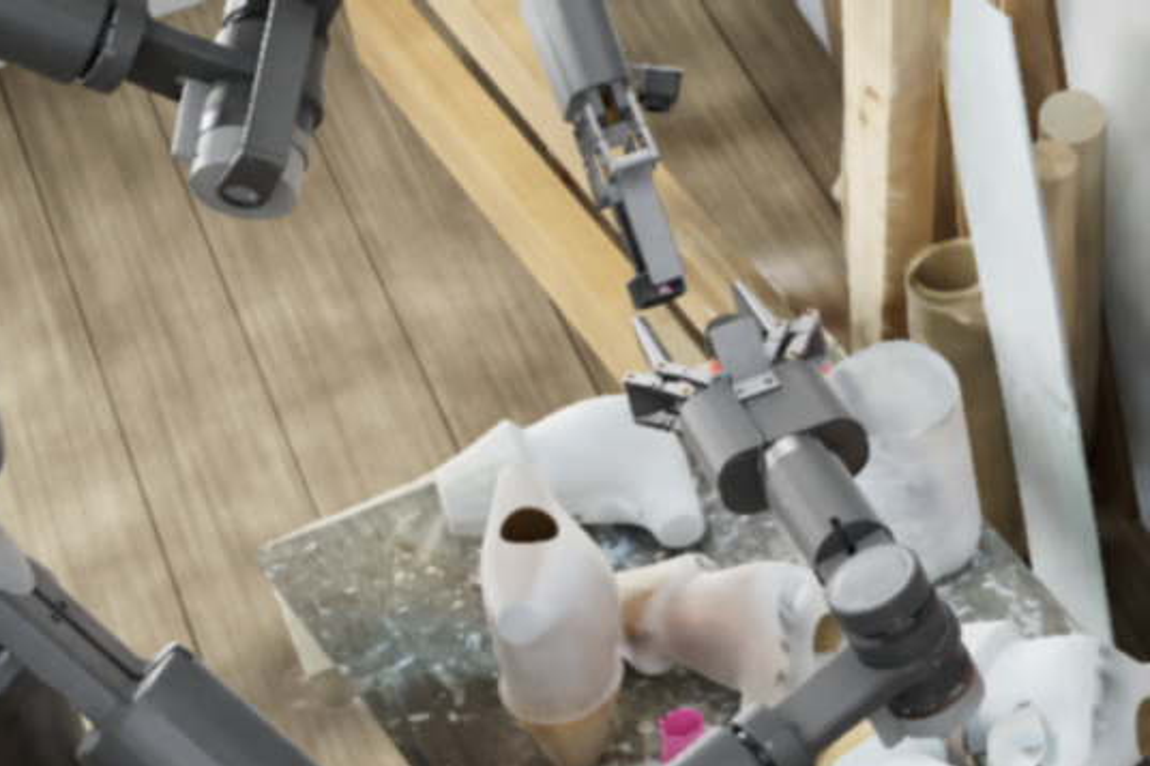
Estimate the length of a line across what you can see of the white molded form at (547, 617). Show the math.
Physical size ~ 8.5 cm
Opposite edges: (489, 627), (619, 605)
Size in pixels = sqrt((619 - 489)**2 + (627 - 605)**2) = 132 px
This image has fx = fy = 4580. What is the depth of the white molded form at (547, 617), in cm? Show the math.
Distance = focal length * physical size / size in pixels = 4580 * 8.5 / 132 = 294.9 cm
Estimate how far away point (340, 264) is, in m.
4.418
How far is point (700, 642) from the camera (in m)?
3.000
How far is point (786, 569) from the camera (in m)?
2.990
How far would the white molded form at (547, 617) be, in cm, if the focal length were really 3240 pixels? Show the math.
Distance = focal length * physical size / size in pixels = 3240 * 8.5 / 132 = 208.6 cm
